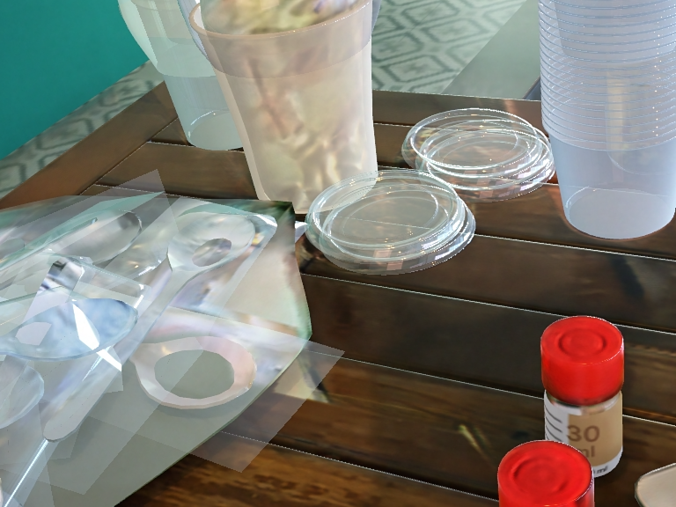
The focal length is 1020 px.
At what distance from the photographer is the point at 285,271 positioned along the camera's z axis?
0.453 metres

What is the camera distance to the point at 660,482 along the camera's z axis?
0.314 meters

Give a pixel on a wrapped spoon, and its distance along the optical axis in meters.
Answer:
(215, 392), 0.381 meters

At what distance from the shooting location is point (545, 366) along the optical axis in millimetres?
326

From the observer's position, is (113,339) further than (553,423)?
Yes

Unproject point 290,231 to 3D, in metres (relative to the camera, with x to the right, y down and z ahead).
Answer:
(-0.023, -0.010, 0.482)

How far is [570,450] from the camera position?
11.14 inches

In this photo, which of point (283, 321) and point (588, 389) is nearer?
point (588, 389)

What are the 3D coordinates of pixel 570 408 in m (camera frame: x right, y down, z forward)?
(0.074, 0.050, 0.327)

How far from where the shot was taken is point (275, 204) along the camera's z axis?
0.506m

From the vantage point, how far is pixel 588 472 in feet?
0.903

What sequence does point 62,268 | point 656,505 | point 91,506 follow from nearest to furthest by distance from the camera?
point 656,505 → point 91,506 → point 62,268

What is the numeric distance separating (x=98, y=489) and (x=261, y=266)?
0.134m

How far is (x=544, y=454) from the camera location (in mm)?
283

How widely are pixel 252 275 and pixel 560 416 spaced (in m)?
0.170

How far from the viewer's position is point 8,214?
1.775 feet

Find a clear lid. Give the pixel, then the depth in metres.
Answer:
(497,137), 0.517 metres
